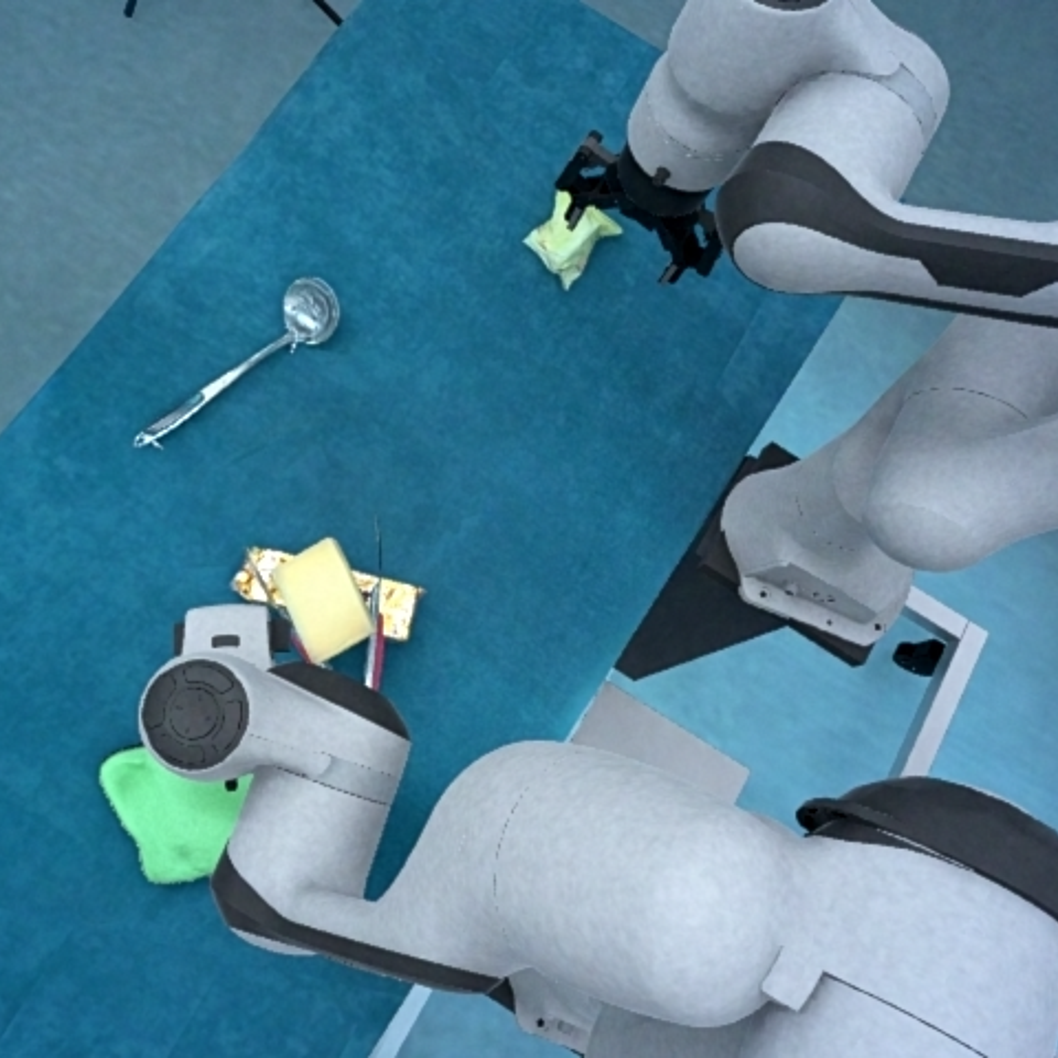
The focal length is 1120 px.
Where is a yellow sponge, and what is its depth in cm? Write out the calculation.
Position in the image: (327, 620)
Edges: (302, 552), (345, 649)
Apparent size = √((345 − 302)² + (649 − 552)²) = 106 px
Physical size ≈ 10.4 cm
Depth = focal length × physical size ÷ apparent size = 1120 × 10.4 ÷ 106 = 109.9 cm
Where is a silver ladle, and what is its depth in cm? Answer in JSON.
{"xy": [318, 316], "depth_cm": 124.6}
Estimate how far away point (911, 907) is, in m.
0.453
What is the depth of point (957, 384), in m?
0.894
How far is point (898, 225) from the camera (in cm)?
64.6
